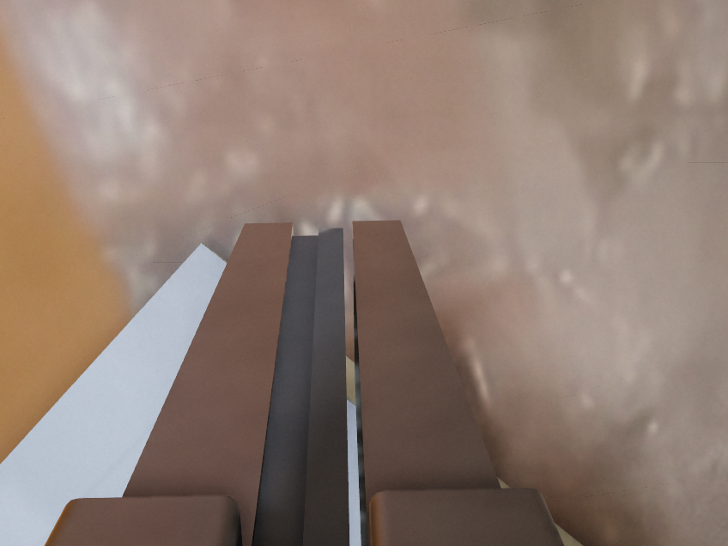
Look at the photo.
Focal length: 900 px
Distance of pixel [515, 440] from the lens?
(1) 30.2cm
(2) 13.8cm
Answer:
(2) 13.8cm
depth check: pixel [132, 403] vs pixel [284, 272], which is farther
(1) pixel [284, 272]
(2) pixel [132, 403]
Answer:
(2) pixel [132, 403]
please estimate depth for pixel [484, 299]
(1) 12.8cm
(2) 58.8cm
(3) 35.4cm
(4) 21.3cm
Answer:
(1) 12.8cm
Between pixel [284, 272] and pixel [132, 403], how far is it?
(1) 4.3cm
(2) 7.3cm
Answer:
(2) 7.3cm
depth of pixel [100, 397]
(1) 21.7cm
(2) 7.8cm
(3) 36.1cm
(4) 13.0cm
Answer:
(4) 13.0cm
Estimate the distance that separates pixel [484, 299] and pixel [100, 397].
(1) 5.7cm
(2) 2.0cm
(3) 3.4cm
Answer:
(1) 5.7cm
